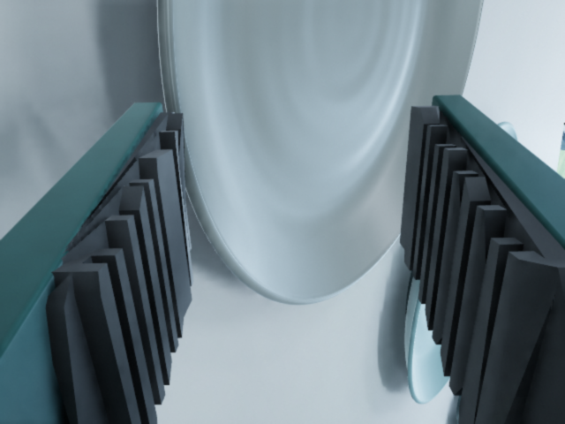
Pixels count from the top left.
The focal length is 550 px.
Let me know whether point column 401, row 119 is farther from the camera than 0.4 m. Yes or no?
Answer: no
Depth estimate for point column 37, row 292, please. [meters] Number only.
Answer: 0.039
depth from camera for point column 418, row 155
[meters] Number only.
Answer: 0.075
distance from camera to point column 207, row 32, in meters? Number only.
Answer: 0.121
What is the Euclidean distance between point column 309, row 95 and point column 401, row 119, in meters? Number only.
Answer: 0.073
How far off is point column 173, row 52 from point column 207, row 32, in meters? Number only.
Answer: 0.025
